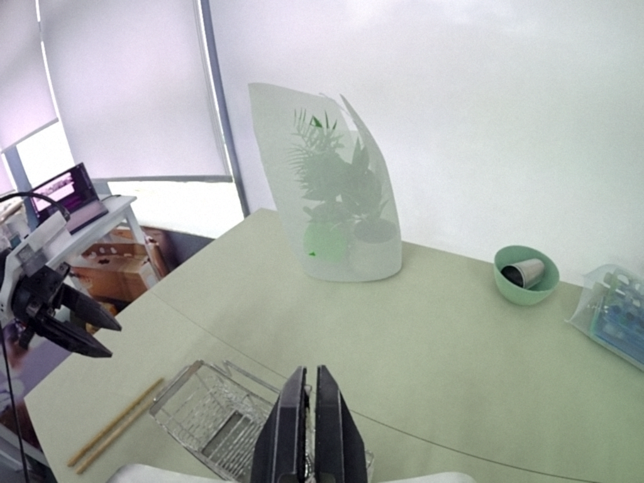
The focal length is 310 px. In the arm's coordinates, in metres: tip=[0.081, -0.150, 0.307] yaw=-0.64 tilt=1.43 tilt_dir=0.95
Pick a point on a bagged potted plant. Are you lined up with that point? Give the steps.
Bagged potted plant: at (316, 209)
Spot straight below the gripper: (339, 482)
Offset right in the image ≈ -0.015 m
Offset up in the image ≈ 0.328 m
Image right, in the arm's axes = (cos(yaw), sin(yaw)) = (cos(-0.64), sin(-0.64)) = (0.802, -0.597)
Image up, in the arm's axes = (-sin(yaw), cos(yaw)) = (0.597, 0.802)
Move = offset right × image right + offset up × image up = -0.015 × (0.802, -0.597) + 0.328 × (0.597, 0.802) = (0.184, 0.272) m
Target = tip + move = (0.081, -0.150) + (0.184, 0.272) = (0.265, 0.122) m
Distance to move = √(0.184² + 0.272²) = 0.328 m
Lined up (within 0.02 m)? 0.328 ≥ 0.02, so no
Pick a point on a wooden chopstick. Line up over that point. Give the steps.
Wooden chopstick: at (122, 427)
Spot straight below the gripper: (339, 482)
Offset right in the image ≈ -0.325 m
Offset up in the image ≈ 0.046 m
Image right, in the arm's axes = (cos(yaw), sin(yaw)) = (cos(-0.64), sin(-0.64)) = (0.802, -0.597)
Image up, in the arm's axes = (-sin(yaw), cos(yaw)) = (0.597, 0.802)
Move = offset right × image right + offset up × image up = -0.325 × (0.802, -0.597) + 0.046 × (0.597, 0.802) = (-0.233, 0.231) m
Target = tip + move = (0.081, -0.150) + (-0.233, 0.231) = (-0.152, 0.081) m
Distance to move = √((-0.233)² + 0.231²) = 0.328 m
Lined up before moving (within 0.02 m)? 0.328 ≥ 0.02, so no
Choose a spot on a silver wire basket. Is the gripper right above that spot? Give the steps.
Silver wire basket: at (217, 453)
Spot straight below the gripper: (339, 482)
Offset right in the image ≈ -0.150 m
Offset up in the image ≈ 0.031 m
Image right, in the arm's axes = (cos(yaw), sin(yaw)) = (cos(-0.64), sin(-0.64)) = (0.802, -0.597)
Image up, in the arm's axes = (-sin(yaw), cos(yaw)) = (0.597, 0.802)
Move = offset right × image right + offset up × image up = -0.150 × (0.802, -0.597) + 0.031 × (0.597, 0.802) = (-0.102, 0.114) m
Target = tip + move = (0.081, -0.150) + (-0.102, 0.114) = (-0.021, -0.036) m
Distance to move = √((-0.102)² + 0.114²) = 0.153 m
Lined up (within 0.02 m)? 0.153 ≥ 0.02, so no
